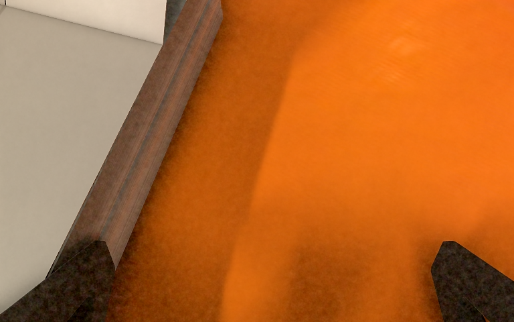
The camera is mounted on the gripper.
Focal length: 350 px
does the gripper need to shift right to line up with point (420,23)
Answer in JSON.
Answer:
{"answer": true}
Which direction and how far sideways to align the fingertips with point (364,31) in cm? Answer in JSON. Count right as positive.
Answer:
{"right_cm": 4.6}
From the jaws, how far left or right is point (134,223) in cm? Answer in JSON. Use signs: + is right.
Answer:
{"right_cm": -4.9}
